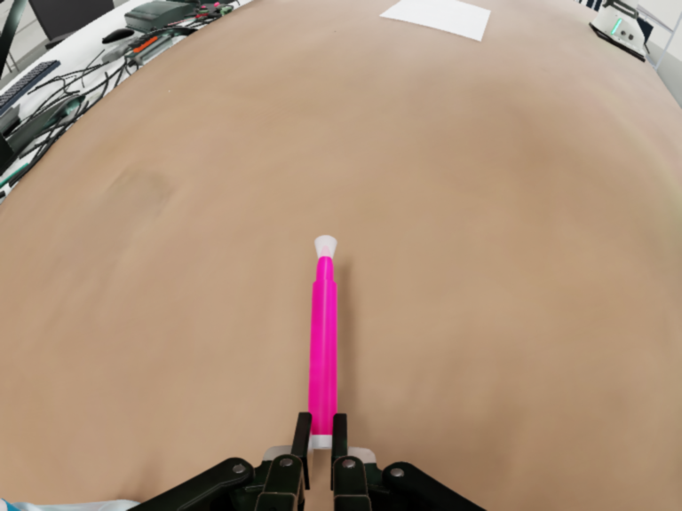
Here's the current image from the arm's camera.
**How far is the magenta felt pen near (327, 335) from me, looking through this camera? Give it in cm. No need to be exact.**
Around 18 centimeters

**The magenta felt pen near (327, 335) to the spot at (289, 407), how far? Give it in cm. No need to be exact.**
Around 7 centimeters

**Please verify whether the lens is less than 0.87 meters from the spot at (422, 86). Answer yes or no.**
Yes

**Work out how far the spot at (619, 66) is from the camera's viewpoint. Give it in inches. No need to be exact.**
Around 23 inches

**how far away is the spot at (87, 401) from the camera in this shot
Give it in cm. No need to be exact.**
Around 20 centimeters

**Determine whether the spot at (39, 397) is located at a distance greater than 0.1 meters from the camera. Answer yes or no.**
Yes

